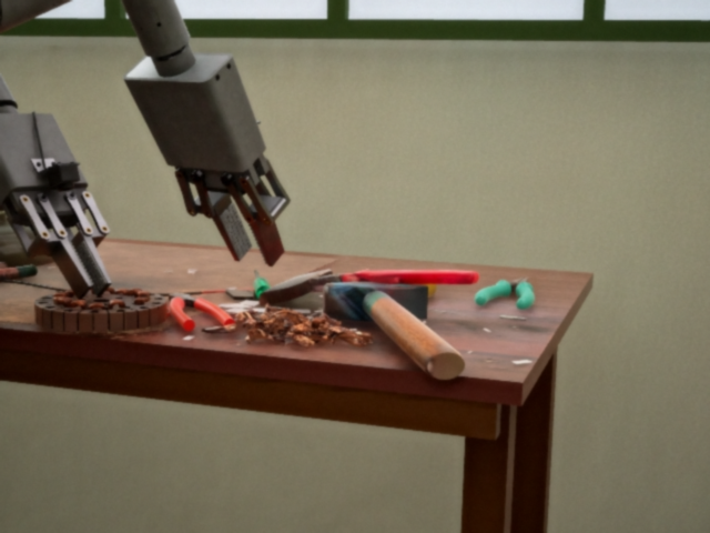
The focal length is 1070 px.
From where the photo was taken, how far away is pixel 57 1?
0.704m

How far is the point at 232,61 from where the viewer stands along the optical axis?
2.901ft

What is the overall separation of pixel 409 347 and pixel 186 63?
302mm

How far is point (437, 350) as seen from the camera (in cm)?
87.2

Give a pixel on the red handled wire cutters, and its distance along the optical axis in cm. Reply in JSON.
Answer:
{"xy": [175, 298], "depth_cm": 112.4}

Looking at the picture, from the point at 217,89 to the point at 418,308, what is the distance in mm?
346

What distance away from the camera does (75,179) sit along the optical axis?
3.526ft

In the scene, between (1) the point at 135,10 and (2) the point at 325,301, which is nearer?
(1) the point at 135,10

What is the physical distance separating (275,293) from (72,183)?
241 mm

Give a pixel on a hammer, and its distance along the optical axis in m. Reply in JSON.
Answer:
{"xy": [398, 325], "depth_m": 0.961}

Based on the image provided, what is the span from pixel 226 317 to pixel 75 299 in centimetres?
15.3

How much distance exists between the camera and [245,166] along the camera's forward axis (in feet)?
3.015

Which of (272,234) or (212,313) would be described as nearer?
(272,234)

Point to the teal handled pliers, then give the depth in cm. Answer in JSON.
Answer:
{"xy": [525, 295], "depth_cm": 118.4}

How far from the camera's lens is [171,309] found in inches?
42.77

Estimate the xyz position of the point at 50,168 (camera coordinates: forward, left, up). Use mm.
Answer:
(1068, 304, 98)

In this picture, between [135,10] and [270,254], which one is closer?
[135,10]

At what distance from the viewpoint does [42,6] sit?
2.270ft

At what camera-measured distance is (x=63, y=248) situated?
1060mm

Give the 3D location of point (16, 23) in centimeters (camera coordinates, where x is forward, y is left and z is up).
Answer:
(68.2, 21.6, 15.5)

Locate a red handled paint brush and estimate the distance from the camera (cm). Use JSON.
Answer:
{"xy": [303, 288], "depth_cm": 114.4}
